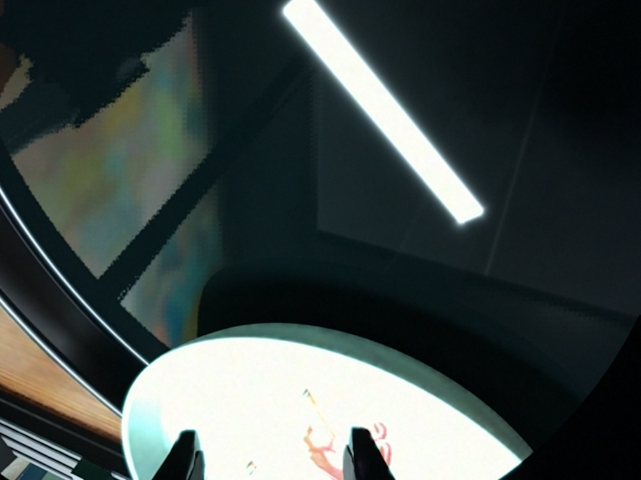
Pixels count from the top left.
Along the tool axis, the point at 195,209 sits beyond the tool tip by 4 inches.
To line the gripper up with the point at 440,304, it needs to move 2 inches to the right.
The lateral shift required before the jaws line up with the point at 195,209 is 1 inch to the left.
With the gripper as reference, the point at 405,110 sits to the right.
